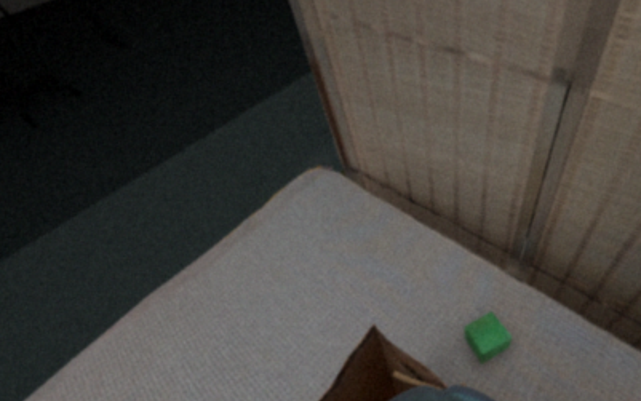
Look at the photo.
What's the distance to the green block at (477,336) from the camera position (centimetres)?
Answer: 51.0
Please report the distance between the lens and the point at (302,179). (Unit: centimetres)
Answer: 93.3
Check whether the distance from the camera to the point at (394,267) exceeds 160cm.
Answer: no
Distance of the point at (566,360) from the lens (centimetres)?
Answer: 48.2
